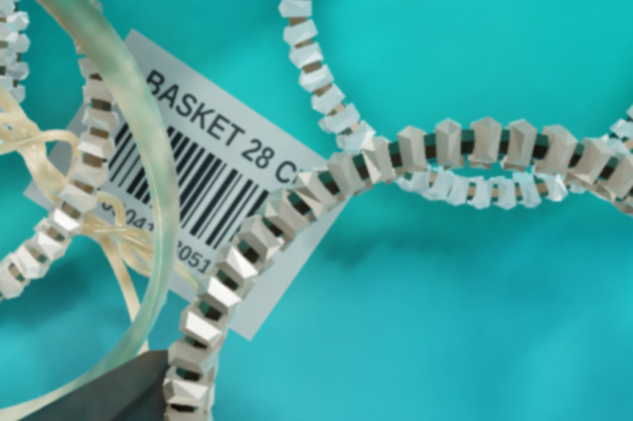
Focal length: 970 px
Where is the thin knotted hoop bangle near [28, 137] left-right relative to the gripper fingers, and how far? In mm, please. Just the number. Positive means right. -54
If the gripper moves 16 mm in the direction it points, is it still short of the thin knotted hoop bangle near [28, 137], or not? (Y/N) Y
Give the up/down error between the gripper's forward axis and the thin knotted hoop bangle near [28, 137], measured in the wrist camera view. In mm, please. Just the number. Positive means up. 22
